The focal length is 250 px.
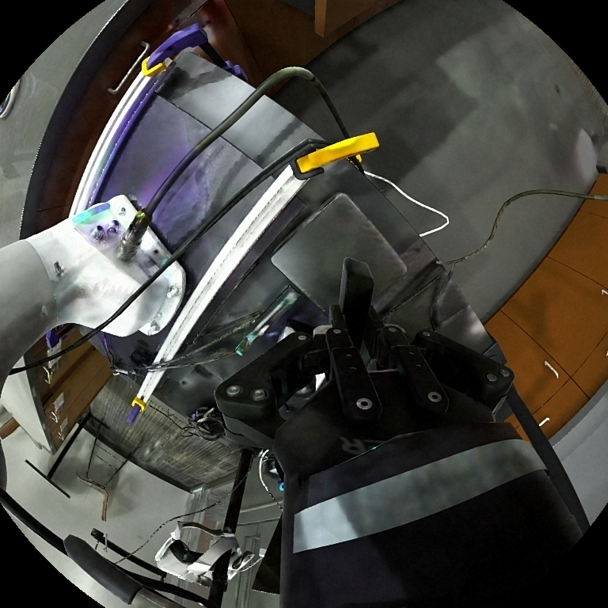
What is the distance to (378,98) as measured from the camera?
81.7cm

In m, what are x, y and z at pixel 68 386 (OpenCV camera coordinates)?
(-1.084, 0.381, 0.741)

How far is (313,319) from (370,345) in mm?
219

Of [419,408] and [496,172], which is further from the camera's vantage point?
[496,172]

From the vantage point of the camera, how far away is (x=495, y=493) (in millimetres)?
24

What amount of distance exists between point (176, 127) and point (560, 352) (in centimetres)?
147.2

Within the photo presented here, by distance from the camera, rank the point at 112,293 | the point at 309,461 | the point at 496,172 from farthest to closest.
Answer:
the point at 496,172 > the point at 112,293 > the point at 309,461

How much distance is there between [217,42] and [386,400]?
0.680 m

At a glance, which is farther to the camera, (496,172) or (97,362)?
(97,362)

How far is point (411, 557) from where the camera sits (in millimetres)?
20

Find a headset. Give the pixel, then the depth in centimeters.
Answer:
[197, 563], 24.8 centimeters

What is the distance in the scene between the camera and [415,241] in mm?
304

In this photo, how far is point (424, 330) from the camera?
4.92 inches

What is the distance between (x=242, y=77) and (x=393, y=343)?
0.422m

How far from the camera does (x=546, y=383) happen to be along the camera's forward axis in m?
0.687

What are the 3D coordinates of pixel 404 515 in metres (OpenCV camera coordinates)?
(0.016, 0.033, 0.027)

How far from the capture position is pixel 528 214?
0.978 metres

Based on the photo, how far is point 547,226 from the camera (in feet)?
3.240
